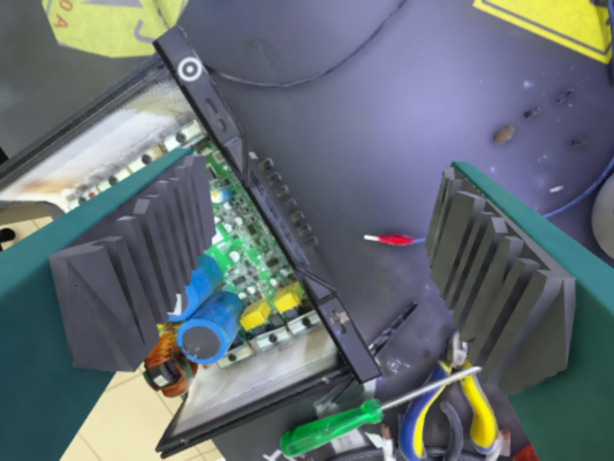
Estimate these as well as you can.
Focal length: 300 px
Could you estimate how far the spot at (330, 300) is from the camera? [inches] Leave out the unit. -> 6.5
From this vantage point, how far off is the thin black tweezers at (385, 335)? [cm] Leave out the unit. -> 24.2
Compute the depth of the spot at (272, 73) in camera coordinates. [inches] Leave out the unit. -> 8.3
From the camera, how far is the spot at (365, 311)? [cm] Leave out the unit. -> 24.4
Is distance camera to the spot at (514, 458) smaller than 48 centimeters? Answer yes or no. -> yes
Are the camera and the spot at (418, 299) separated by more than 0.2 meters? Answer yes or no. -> yes
